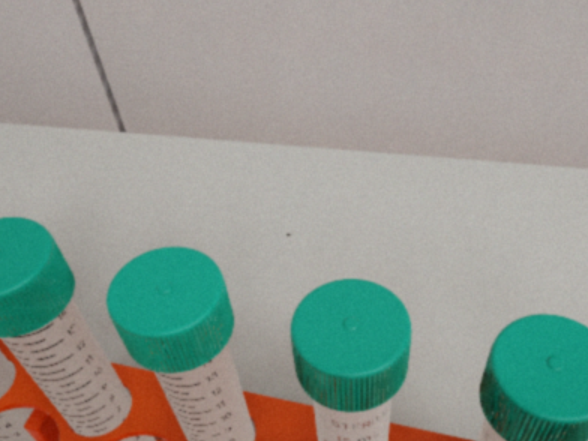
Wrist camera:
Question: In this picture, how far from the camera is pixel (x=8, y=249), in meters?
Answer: 0.132

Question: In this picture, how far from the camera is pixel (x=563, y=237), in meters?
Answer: 0.282

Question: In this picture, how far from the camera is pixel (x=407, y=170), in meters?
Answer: 0.322

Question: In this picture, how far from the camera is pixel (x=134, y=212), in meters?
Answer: 0.315

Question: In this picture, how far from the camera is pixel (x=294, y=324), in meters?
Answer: 0.113

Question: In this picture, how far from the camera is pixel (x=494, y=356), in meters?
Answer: 0.105

